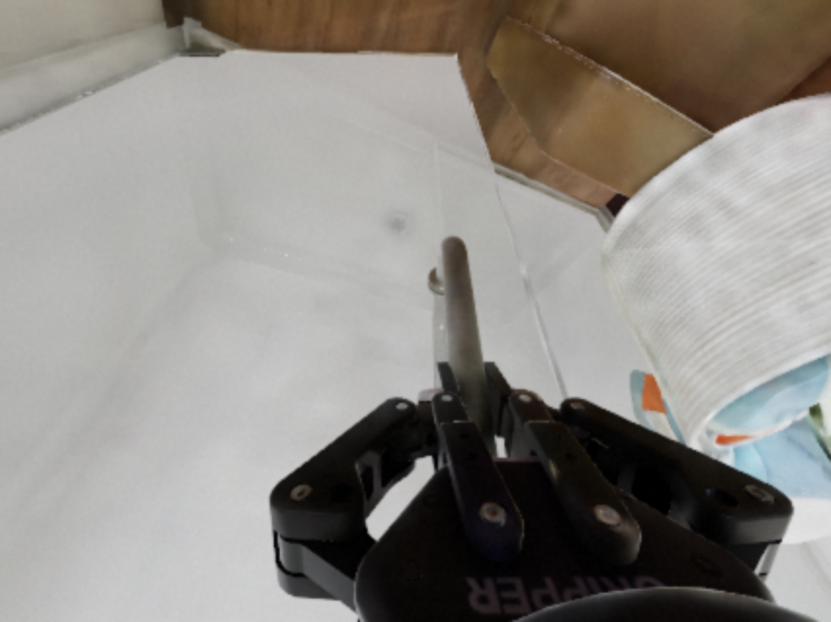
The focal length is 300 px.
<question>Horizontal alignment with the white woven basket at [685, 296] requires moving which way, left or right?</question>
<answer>That's right.</answer>
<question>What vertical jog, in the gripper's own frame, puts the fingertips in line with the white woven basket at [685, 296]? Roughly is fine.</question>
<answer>Target offset 0.01 m up.</answer>
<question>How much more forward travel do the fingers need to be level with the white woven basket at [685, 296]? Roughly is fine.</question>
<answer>Roughly 0.18 m ahead of the tips.</answer>
